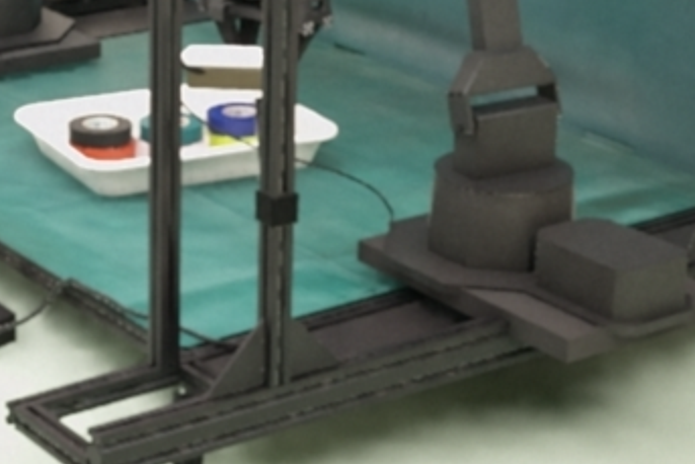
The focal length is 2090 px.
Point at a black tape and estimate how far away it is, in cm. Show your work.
Pixel: (90, 134)
Edges: (67, 131), (133, 131)
Size in pixels = 133 - 67 = 66 px
Real size ≈ 7.0 cm
Depth = focal length × real size / size in pixels = 2090 × 7.0 / 66 = 221.7 cm
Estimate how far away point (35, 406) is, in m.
1.650
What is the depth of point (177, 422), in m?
1.571
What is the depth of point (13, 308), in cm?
207.4
